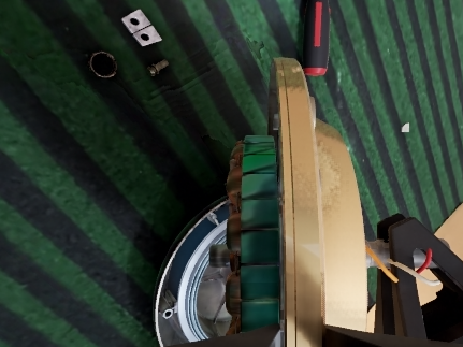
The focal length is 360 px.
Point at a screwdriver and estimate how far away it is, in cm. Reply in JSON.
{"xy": [319, 33], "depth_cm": 35.3}
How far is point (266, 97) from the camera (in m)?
0.363
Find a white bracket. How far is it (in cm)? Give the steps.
Pixel: (139, 13)
Opposite edges: (133, 35), (150, 22)
Size in the image = sqrt((150 - 133)**2 + (35 - 22)**2) = 21 px
Physical size ~ 1.7 cm
Depth = focal length * physical size / size in the image = 360 * 1.7 / 21 = 29.1 cm
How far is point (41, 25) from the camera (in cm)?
24.4
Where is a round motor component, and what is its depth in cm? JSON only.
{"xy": [289, 174], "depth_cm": 9.9}
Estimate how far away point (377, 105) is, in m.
0.466
